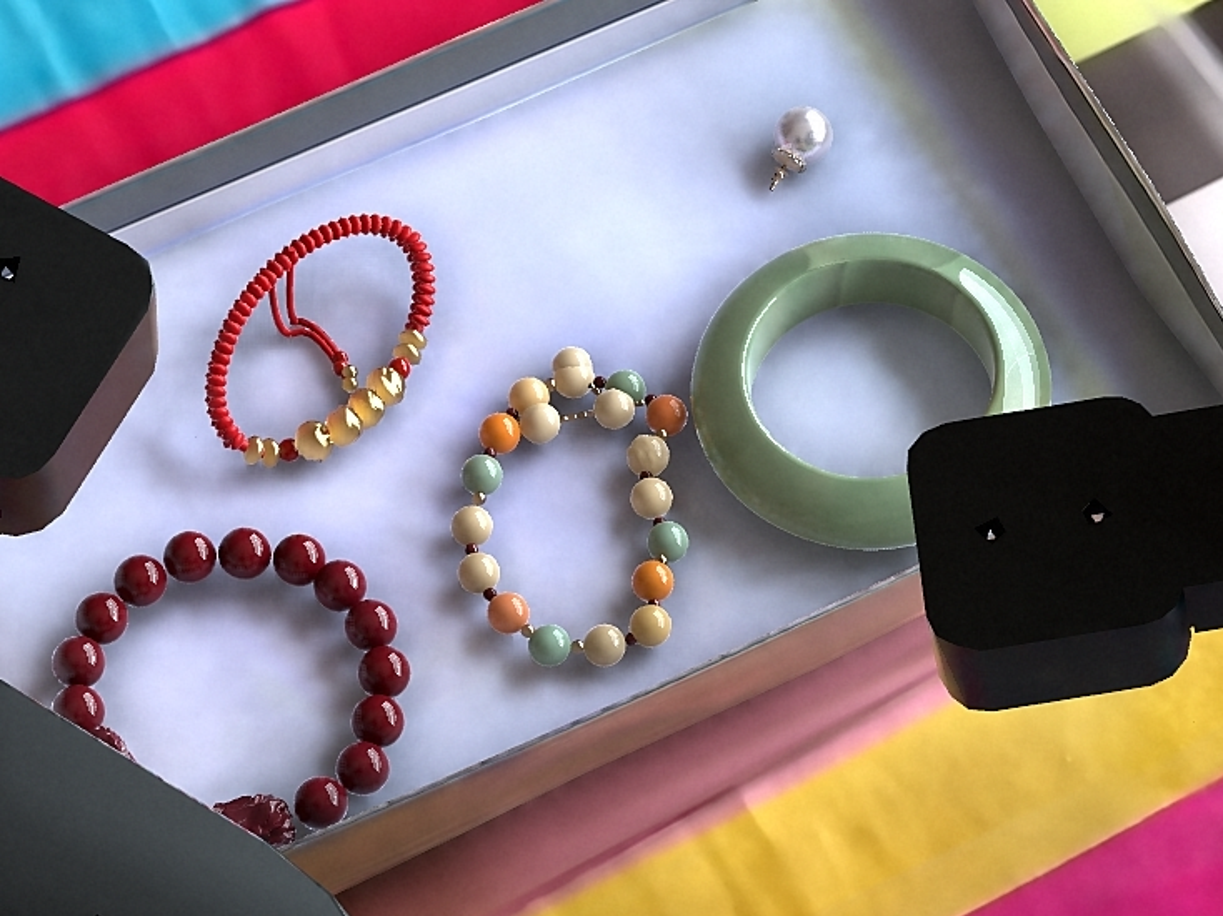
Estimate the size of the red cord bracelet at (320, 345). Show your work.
Physical size: about 7.0 cm
Edge pixels: (233, 449), (417, 231)
Size in pixels = sqrt((417 - 233)^2 + (449 - 231)^2) = 285 px
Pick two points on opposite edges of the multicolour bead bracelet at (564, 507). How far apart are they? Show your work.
Physical size: about 5.3 cm
Edge pixels: (464, 487), (684, 531)
Size in pixels = sqrt((684 - 464)^2 + (531 - 487)^2) = 224 px
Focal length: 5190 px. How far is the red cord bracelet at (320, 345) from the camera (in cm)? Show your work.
Distance = focal length * physical size / size in pixels = 5190 * 7.0 / 285 = 127.5 cm
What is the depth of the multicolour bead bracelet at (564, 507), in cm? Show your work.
Distance = focal length * physical size / size in pixels = 5190 * 5.3 / 224 = 122.8 cm
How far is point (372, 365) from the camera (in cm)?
123.0
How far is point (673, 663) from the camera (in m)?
1.190
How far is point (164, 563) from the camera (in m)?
1.194
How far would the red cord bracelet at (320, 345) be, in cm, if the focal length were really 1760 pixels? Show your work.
Distance = focal length * physical size / size in pixels = 1760 * 7.0 / 285 = 43.2 cm
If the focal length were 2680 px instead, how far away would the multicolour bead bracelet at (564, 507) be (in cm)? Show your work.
Distance = focal length * physical size / size in pixels = 2680 * 5.3 / 224 = 63.4 cm
